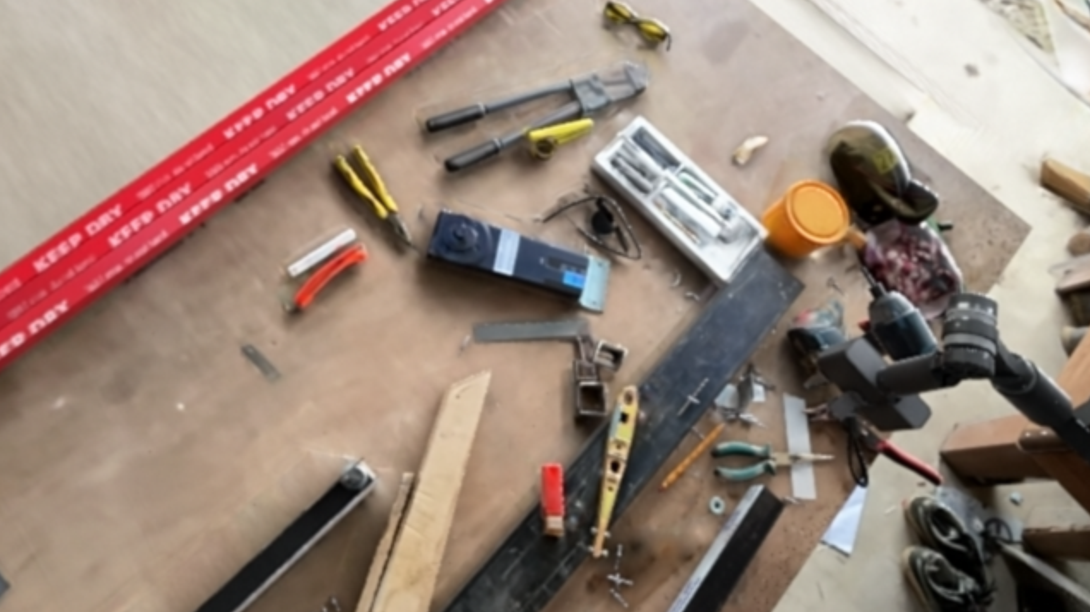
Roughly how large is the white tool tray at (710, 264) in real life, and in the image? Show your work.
Physical size ≈ 33.3 cm
Edge pixels: (615, 140), (745, 262)
Size in the image = √((745 - 615)² + (262 - 140)²) = 178 px
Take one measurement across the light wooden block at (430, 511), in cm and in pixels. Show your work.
Physical size ≈ 9.2 cm
Edge pixels: (394, 499), (452, 518)
Size in the image = √((452 - 394)² + (518 - 499)²) = 61 px
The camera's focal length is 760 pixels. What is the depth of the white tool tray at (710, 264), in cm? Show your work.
Depth = focal length × physical size / size in the image = 760 × 33.3 / 178 = 142.2 cm
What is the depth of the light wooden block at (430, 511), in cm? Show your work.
Depth = focal length × physical size / size in the image = 760 × 9.2 / 61 = 114.6 cm
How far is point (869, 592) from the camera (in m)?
2.092
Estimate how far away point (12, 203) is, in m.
2.165
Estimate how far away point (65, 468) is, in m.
1.140
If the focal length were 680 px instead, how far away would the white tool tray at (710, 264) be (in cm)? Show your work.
Depth = focal length × physical size / size in the image = 680 × 33.3 / 178 = 127.2 cm
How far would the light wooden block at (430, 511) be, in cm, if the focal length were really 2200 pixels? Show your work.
Depth = focal length × physical size / size in the image = 2200 × 9.2 / 61 = 331.8 cm
